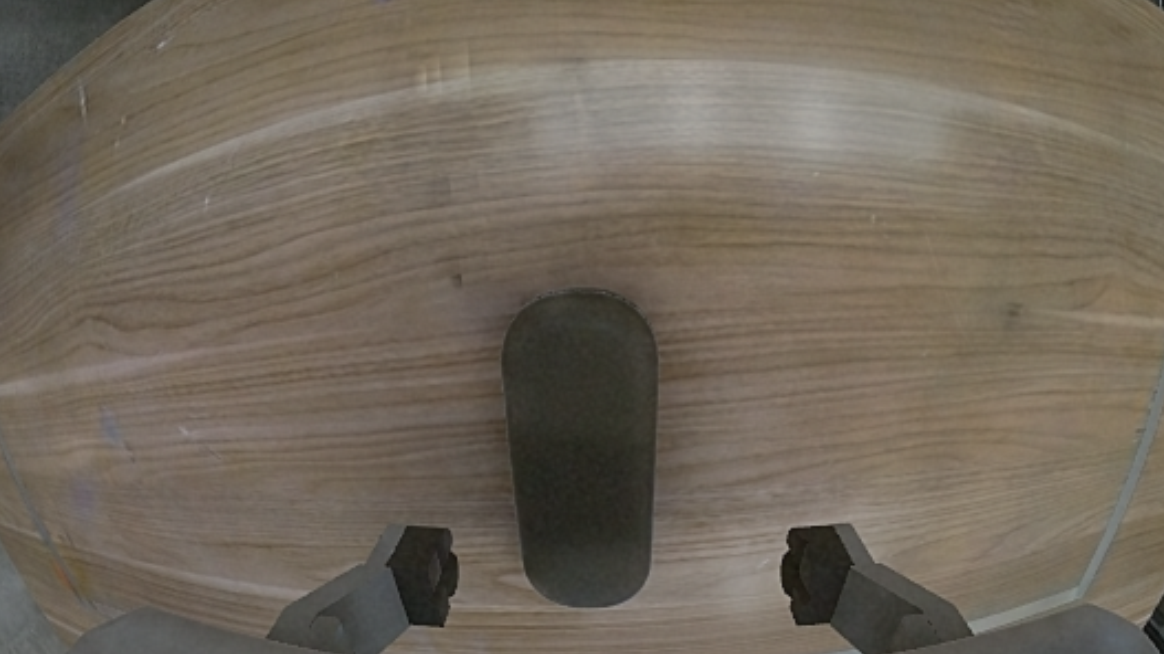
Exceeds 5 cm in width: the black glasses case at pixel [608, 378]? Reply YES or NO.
YES.

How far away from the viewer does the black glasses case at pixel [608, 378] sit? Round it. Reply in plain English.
The black glasses case at pixel [608, 378] lies at roughly 20 cm from the camera.

